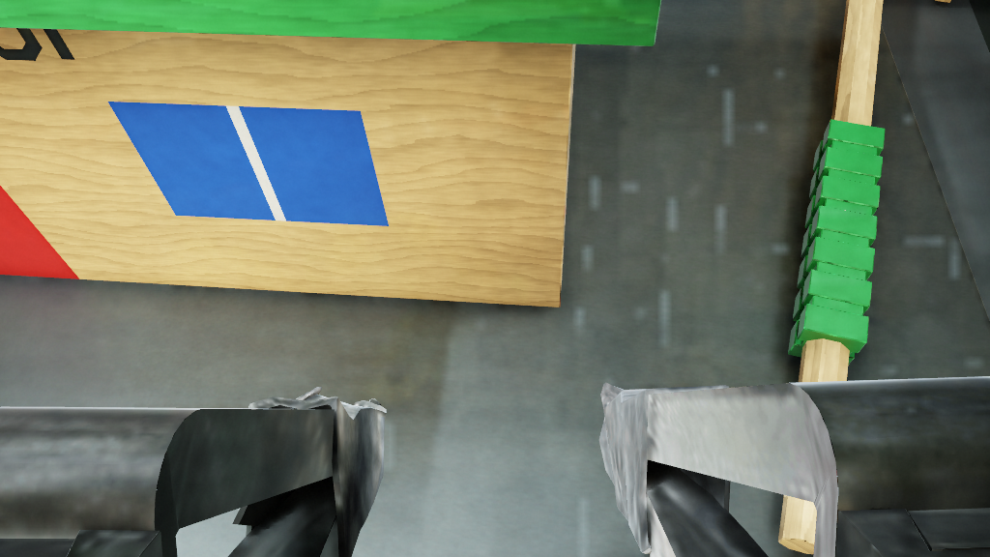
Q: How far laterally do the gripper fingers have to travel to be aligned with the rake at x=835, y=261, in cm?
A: 9.5 centimeters right
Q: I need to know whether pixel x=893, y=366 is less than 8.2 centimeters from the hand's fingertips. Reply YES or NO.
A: NO
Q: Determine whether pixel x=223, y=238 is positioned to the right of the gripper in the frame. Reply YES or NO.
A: NO
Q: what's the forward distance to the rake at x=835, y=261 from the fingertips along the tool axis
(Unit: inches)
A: about 3.2 inches
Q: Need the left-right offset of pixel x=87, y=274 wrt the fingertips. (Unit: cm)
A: 12.8 centimeters left
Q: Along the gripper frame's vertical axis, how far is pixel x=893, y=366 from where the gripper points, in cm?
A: 1.8 centimeters down
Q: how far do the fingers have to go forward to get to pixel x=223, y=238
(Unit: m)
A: about 0.089 meters
